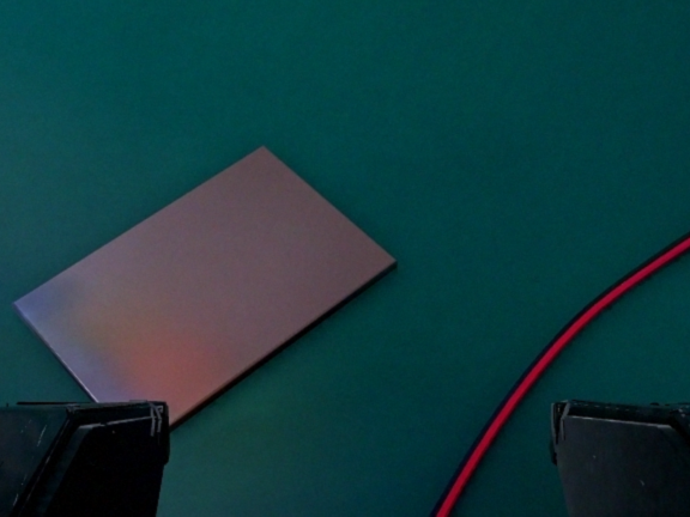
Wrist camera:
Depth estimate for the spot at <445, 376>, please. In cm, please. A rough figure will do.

29 centimetres.

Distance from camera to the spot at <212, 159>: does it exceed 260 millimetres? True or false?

True.

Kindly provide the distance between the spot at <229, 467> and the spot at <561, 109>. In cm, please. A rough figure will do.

16 centimetres.

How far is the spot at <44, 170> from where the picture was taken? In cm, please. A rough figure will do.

33 centimetres.

